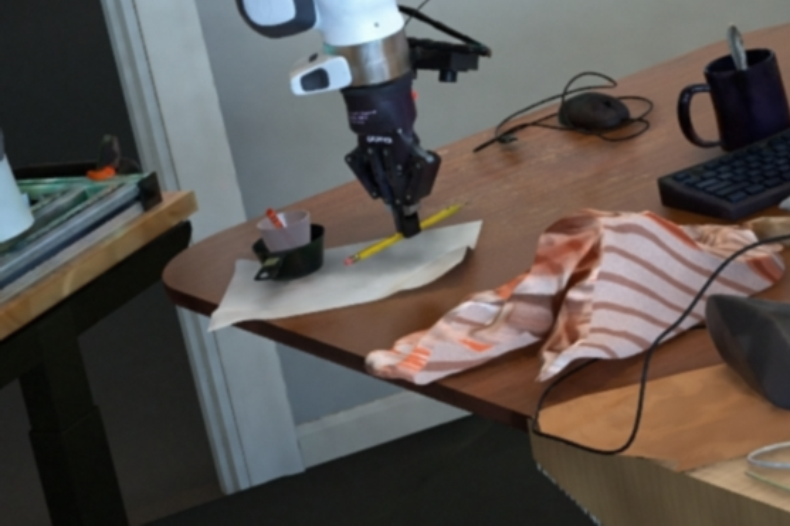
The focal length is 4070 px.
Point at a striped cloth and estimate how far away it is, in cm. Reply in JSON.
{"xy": [627, 299], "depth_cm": 392.5}
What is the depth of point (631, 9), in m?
6.248
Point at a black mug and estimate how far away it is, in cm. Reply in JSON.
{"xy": [755, 119], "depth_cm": 445.2}
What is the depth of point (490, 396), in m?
3.883
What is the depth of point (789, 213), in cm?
422.7
